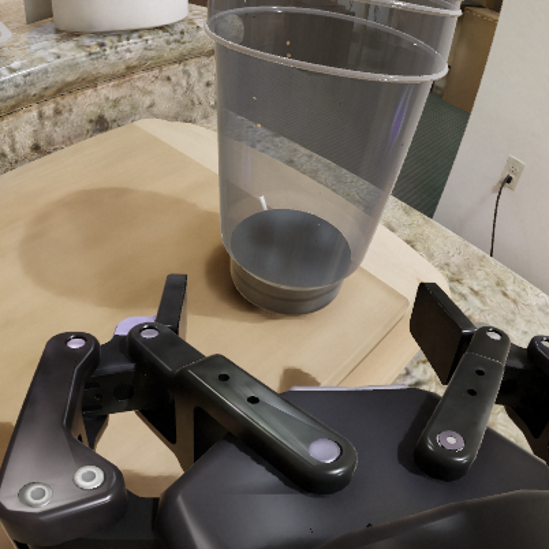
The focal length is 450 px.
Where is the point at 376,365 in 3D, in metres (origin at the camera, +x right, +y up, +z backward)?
(0.057, -0.051, -0.242)

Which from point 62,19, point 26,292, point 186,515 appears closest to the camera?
point 186,515

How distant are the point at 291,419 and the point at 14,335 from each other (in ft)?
0.60

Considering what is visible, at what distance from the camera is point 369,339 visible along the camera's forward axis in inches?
9.16

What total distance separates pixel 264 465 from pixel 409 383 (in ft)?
0.65

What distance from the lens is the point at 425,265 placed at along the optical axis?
0.31 metres

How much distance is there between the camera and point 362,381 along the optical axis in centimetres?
23.3

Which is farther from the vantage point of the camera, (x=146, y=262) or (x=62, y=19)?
(x=62, y=19)

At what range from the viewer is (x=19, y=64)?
27.1cm

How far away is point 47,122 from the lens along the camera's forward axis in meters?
0.32

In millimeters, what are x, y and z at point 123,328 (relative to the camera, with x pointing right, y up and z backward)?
(-43, -16, -121)

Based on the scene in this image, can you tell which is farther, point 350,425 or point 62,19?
point 62,19

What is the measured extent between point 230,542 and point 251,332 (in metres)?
0.17

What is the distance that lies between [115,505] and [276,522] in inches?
1.07

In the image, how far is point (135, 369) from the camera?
0.350ft

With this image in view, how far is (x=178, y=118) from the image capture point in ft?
1.43

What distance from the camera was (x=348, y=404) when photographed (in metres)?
0.10
